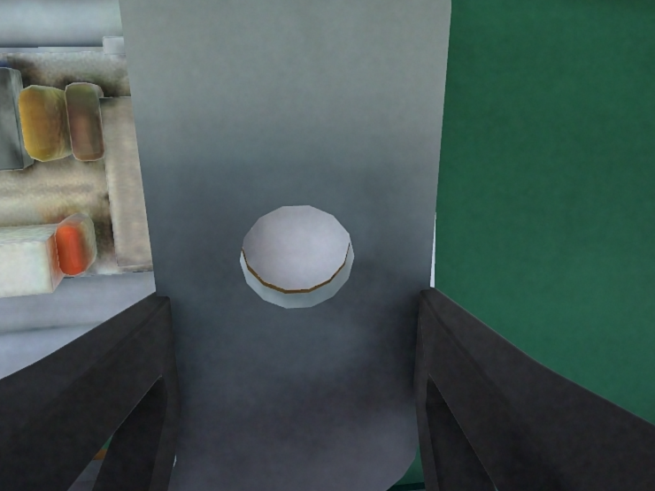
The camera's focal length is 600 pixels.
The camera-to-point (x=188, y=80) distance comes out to seventy-seven millimetres.
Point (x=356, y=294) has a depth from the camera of ninety-one millimetres.
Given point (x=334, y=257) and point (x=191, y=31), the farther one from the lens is point (x=334, y=257).
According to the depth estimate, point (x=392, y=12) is seventy-five millimetres from the camera.
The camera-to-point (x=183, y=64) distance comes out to seventy-six millimetres.
